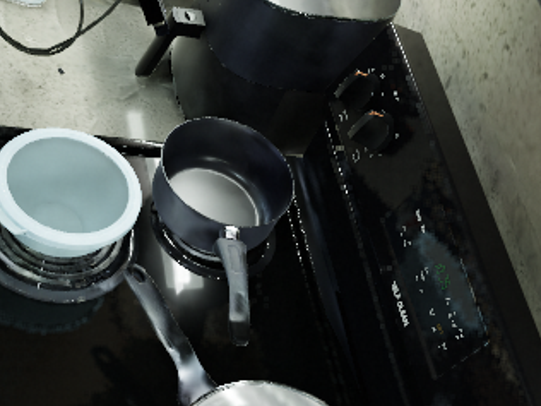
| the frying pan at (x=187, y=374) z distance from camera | 116 cm |
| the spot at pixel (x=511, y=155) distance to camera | 129 cm |
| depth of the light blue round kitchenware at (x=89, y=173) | 126 cm |
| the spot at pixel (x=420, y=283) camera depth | 121 cm |
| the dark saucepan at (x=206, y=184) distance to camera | 145 cm |
